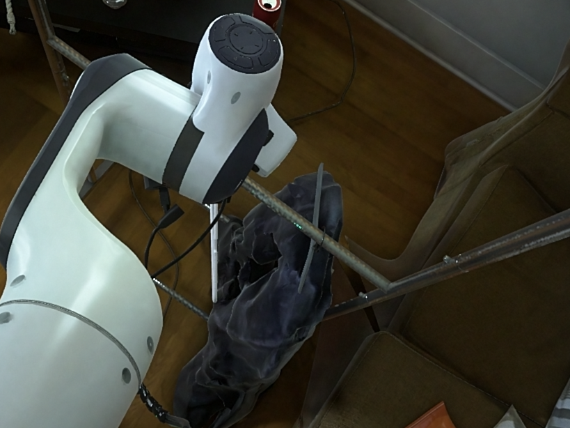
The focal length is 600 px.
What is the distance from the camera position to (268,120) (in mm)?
699

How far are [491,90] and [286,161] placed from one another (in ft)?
2.556

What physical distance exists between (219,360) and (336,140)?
35.32 inches

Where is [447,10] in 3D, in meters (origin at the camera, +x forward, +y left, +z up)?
(1.915, -0.519, 0.646)

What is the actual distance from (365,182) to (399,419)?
2.781ft

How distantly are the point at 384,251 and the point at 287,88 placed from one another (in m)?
0.619

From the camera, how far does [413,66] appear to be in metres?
2.103

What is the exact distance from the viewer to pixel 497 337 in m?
1.420

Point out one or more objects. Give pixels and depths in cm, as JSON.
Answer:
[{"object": "white hanger", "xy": [214, 241], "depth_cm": 111.2}, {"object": "metal clothes rack", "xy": [538, 235], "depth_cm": 58.2}]

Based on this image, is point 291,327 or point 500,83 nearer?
point 291,327

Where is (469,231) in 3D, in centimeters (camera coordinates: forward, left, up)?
(149.4, -45.9, -4.4)

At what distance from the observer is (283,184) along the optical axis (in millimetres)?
1907

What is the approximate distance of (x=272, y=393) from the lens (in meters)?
1.743

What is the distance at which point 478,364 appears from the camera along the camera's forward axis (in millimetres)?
1400

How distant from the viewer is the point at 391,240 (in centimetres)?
192.8

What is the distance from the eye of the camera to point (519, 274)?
1.476 meters

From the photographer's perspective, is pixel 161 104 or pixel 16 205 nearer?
pixel 16 205

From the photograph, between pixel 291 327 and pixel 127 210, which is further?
pixel 127 210
